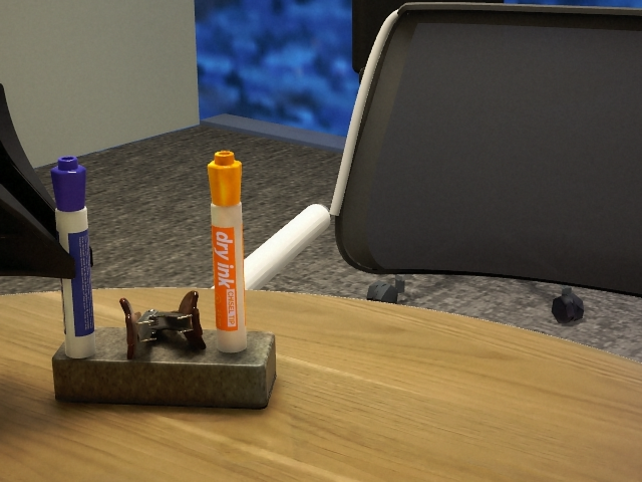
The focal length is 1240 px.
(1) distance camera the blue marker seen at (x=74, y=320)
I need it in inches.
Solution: 28.1 inches
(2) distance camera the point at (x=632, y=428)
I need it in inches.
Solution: 27.2 inches
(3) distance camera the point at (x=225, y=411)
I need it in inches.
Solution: 28.2 inches
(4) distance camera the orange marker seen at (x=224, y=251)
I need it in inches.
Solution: 27.8 inches
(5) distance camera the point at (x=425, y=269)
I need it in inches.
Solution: 47.4 inches
